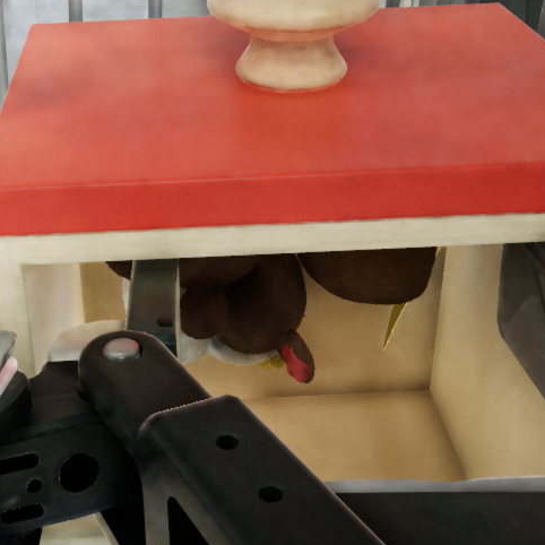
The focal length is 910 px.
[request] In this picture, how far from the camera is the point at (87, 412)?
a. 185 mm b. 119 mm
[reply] b
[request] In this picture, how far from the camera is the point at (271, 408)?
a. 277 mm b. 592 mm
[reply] a
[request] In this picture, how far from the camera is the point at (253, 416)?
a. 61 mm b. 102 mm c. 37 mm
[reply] b
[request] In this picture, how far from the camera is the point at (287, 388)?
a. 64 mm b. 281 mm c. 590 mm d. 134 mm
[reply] b
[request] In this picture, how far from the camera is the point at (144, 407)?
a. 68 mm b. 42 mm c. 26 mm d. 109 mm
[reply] d
